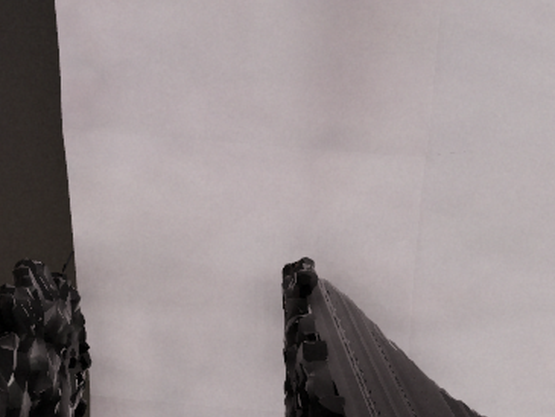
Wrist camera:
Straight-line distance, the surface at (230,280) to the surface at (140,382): 2 cm.
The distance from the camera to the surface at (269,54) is 10 cm.
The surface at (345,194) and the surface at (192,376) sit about 3 cm from each other.
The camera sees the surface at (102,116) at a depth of 10 cm.
